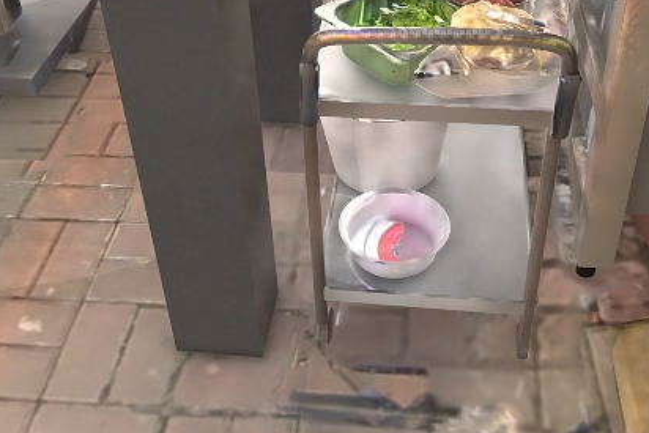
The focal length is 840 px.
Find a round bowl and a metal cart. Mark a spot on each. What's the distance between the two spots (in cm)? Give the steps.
Round bowl: at (408, 230), depth ≈ 135.9 cm
Metal cart: at (481, 244), depth ≈ 133.3 cm
Offset in the image plane ≈ 11.3 cm
Depth offset = 135.9 − 133.3 = 2.6 cm
Total distance = √(offset in the image plane² + depth offset²) = √(11.3² + 2.6²) = 11.6 cm
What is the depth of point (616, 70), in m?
1.128
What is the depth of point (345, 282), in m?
1.279
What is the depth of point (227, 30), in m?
1.010
